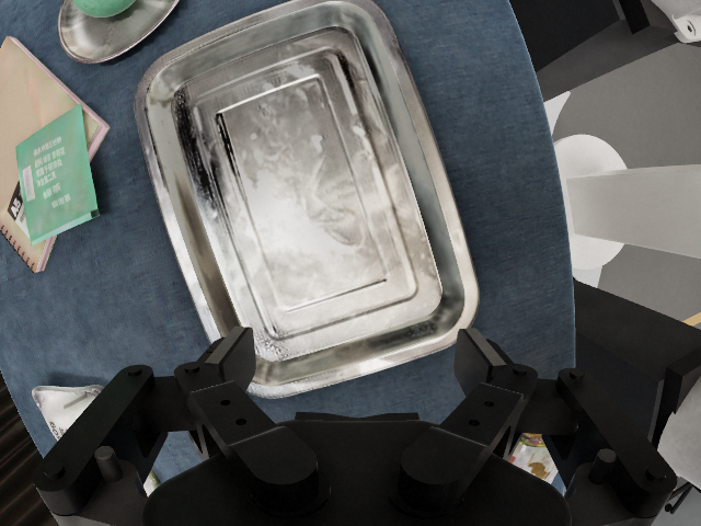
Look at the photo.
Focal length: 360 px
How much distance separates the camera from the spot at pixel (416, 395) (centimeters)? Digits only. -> 25.5
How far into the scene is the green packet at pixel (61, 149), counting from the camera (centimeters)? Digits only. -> 20.2
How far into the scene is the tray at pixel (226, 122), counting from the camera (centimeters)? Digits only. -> 22.1
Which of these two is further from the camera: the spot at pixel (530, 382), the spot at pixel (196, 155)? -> spot at pixel (196, 155)
